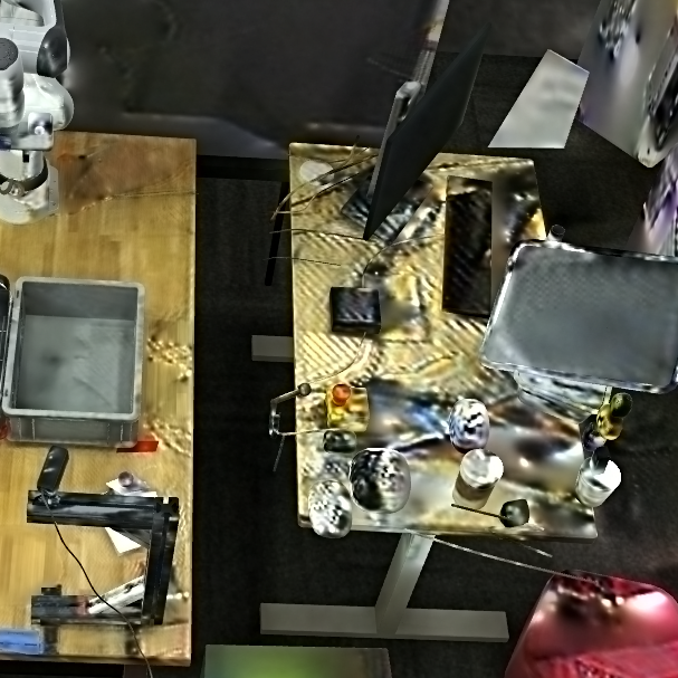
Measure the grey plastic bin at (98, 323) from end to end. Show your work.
Physical span ≈ 30.0 cm
Endpoints: (6, 358), (141, 365)
Span in the image = √((141 − 6)² + (365 − 358)²) = 135 px
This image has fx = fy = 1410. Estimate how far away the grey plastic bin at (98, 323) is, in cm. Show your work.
Distance = focal length × physical span / span in the image = 1410 × 30.0 / 135 = 313.3 cm
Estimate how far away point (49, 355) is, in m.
3.286
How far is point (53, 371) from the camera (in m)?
3.260
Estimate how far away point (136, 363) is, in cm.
314.2
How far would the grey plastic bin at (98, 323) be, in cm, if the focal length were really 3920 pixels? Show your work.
Distance = focal length × physical span / span in the image = 3920 × 30.0 / 135 = 871.1 cm
